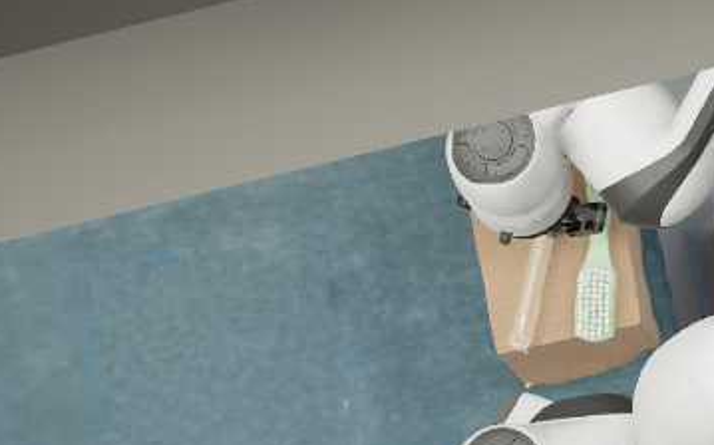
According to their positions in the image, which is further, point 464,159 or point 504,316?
point 504,316

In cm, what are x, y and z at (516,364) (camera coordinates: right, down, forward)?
(13.9, 12.4, 395.1)

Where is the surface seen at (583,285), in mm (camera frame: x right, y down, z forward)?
(195, 54, 3890)

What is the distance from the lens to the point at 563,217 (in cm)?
376.2

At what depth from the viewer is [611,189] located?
3588 millimetres

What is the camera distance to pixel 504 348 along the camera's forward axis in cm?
389.8

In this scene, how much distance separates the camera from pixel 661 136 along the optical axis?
356.4 centimetres

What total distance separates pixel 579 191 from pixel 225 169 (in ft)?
6.314

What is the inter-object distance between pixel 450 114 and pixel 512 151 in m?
1.559

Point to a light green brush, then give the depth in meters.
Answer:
(595, 324), 3.883 meters

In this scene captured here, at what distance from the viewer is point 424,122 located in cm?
200.1

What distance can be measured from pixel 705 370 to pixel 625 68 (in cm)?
137.6

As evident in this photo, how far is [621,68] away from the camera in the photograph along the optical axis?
198.8 centimetres

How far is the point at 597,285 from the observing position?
388.9 cm

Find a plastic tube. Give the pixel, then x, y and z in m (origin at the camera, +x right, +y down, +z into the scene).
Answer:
(534, 283), at (0.152, 0.052, 3.881)

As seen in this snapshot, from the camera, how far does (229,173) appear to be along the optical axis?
201.3 centimetres

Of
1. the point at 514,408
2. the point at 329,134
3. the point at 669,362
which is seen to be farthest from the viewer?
the point at 514,408

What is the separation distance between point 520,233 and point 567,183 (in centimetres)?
5.8
